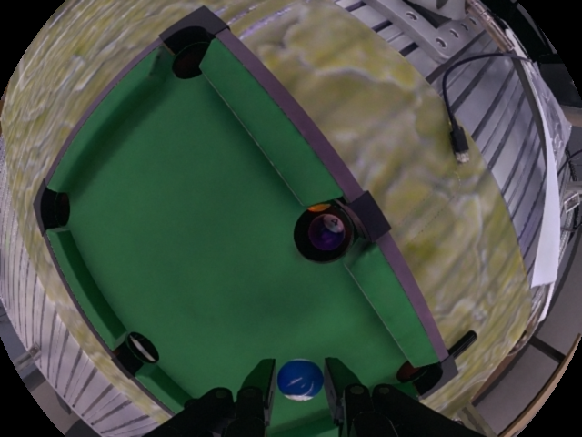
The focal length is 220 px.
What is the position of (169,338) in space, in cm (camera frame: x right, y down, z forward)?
(-9.1, 9.0, 12.7)

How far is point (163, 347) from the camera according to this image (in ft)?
0.420

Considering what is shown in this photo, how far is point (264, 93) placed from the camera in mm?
98

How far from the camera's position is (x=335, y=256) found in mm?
161

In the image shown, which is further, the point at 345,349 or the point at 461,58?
the point at 461,58

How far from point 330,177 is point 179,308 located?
0.415 feet

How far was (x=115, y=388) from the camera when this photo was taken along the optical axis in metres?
0.196

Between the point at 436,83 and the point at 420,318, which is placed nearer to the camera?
the point at 420,318

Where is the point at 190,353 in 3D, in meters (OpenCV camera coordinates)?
(-0.075, 0.101, 0.128)

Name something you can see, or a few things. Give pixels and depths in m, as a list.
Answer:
- black cable (462,145): 0.158 m
- purple pool ball (332,236): 0.134 m
- wooden cue stick (465,340): 0.172 m
- blue pool ball (300,381): 0.084 m

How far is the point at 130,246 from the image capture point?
121 millimetres

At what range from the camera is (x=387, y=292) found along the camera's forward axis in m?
0.106

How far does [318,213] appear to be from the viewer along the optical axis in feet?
0.520

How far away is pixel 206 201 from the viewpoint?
0.119 meters

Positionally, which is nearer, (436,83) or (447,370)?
(447,370)

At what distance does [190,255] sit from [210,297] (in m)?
0.029

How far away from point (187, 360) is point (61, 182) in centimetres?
17.4

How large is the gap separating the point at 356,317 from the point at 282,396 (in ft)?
0.302
